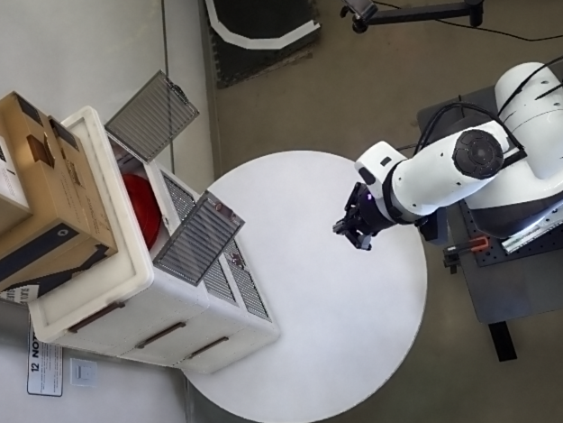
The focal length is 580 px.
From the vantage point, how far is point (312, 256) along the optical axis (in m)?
1.89

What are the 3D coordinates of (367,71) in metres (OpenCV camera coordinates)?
(0.407, -0.667, 2.891)

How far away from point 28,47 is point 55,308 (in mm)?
865

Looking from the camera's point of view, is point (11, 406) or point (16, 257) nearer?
point (16, 257)

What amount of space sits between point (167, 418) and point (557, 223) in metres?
1.30

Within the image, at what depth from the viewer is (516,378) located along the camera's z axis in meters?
2.25

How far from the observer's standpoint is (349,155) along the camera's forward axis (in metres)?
2.78

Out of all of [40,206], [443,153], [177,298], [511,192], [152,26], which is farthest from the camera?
[152,26]

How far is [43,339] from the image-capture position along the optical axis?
1133mm

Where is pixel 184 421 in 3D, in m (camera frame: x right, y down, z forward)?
(-0.344, 0.747, 1.980)

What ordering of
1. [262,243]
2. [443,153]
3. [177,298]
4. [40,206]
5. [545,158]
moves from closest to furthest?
[443,153], [40,206], [545,158], [177,298], [262,243]

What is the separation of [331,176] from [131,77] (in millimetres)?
892

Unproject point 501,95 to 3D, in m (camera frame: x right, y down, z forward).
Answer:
(0.404, -0.213, 1.143)

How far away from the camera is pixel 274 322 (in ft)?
6.01

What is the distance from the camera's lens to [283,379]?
1786 mm

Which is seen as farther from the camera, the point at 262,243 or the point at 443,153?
the point at 262,243

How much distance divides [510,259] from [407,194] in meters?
0.69

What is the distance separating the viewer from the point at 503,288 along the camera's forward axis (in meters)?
1.42

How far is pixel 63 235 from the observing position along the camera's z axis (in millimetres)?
1020

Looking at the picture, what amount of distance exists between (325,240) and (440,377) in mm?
860

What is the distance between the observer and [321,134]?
2.86 metres

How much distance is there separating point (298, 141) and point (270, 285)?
115.4 cm

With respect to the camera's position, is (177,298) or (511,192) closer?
(511,192)
